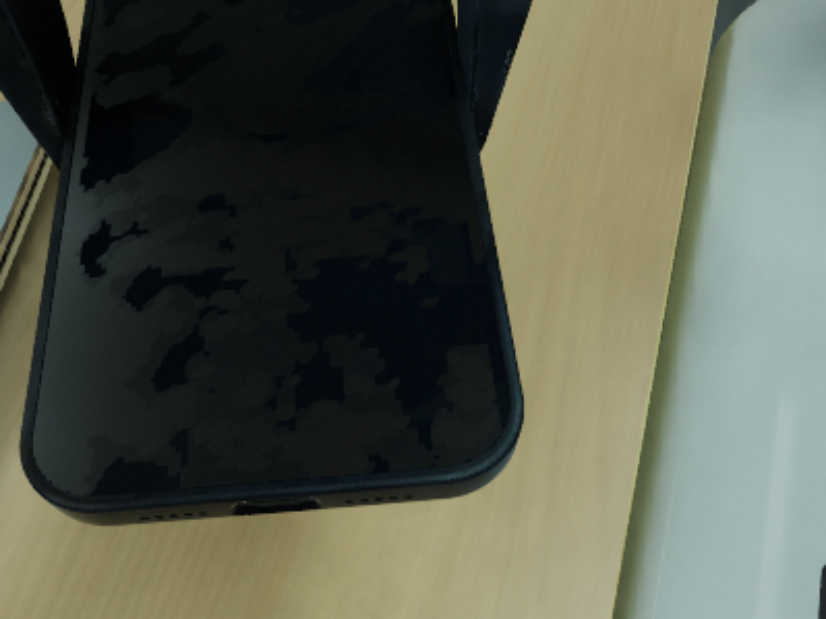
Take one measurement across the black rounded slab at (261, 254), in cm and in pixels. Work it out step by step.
Real size ≈ 8.0 cm
Edge pixels: (48, 254), (496, 254)
Size in the image = 496 - 48 = 448 px
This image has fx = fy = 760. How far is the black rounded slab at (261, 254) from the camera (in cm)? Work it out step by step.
Distance from the camera = focal length · real size / size in the image = 760 · 8.0 / 448 = 13.6 cm
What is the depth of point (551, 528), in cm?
22.9
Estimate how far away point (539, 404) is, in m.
0.25
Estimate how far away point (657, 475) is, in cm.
25.0
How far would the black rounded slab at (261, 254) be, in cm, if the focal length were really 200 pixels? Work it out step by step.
Distance from the camera = focal length · real size / size in the image = 200 · 8.0 / 448 = 3.6 cm
